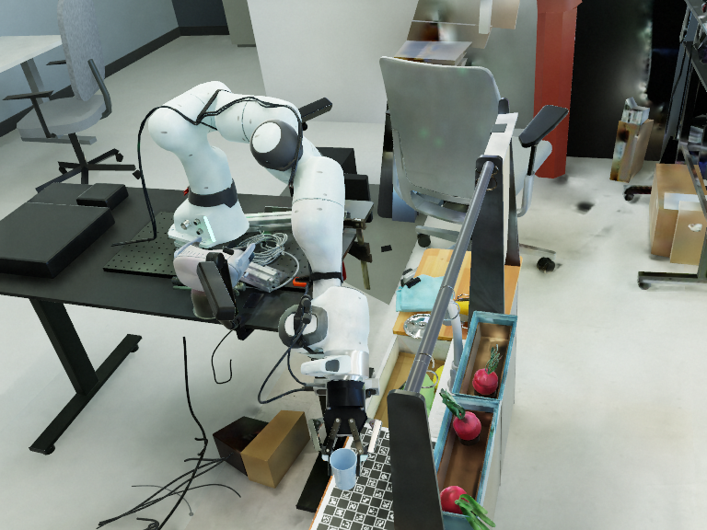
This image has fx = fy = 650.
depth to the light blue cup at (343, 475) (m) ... 1.17
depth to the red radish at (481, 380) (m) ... 1.32
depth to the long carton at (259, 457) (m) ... 1.98
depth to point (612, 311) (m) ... 2.54
